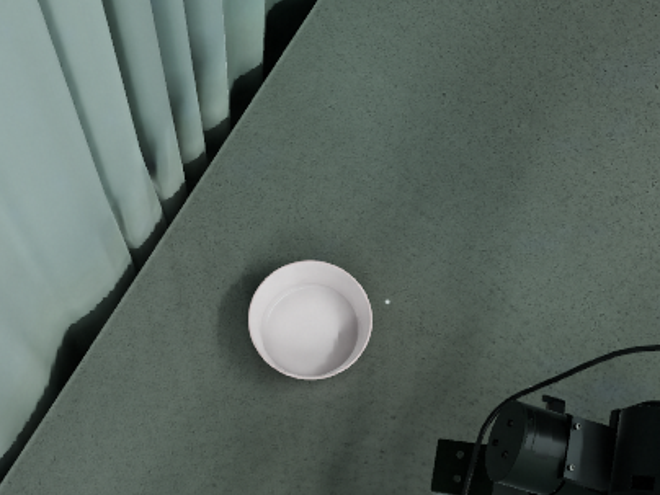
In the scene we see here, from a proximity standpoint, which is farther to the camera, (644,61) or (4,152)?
(644,61)

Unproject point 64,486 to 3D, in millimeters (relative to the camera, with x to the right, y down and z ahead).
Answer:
(-260, 234, 1269)

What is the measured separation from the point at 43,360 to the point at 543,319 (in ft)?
1.68

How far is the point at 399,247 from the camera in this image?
4.479 ft

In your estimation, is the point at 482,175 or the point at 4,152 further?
the point at 482,175

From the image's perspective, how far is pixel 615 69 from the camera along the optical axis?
1445 mm

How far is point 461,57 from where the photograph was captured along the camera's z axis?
1444 millimetres

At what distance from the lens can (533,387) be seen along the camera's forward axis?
98.5cm

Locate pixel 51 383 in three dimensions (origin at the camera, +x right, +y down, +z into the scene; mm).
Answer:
(-291, 142, 1358)

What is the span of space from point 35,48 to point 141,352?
475 millimetres

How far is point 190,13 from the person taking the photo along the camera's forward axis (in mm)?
1216

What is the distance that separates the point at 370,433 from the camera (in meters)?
1.30

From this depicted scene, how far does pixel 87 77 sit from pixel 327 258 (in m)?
0.41

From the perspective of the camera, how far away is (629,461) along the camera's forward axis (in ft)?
2.88

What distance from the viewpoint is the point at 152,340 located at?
132.2cm

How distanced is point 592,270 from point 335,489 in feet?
1.16
